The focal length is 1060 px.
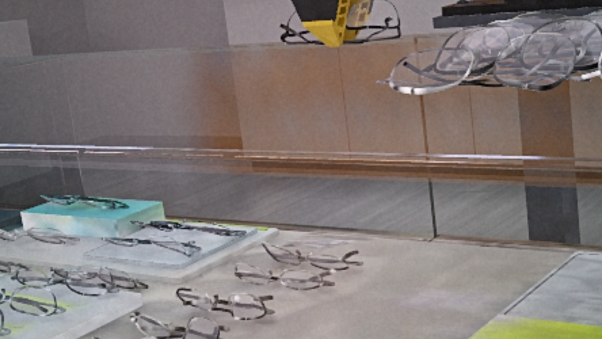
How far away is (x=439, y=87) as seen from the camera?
2.287ft

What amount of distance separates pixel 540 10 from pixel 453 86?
437mm

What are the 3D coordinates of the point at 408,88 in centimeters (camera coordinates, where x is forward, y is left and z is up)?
(70.9, -7.2, 5.4)

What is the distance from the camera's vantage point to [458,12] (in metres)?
1.144

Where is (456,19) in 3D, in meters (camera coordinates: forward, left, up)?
(1.142, -0.168, 0.162)

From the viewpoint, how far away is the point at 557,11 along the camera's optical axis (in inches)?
42.29

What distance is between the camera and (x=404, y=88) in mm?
711

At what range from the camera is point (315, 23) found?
100.2 cm

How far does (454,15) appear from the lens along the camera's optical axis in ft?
3.764

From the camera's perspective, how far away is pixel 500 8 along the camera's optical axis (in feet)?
3.657

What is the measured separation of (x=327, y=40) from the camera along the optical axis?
3.338ft

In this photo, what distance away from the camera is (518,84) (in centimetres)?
66.3

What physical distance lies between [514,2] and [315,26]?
23.7 centimetres

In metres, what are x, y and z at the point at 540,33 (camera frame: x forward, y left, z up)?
(0.669, -0.152, 0.086)
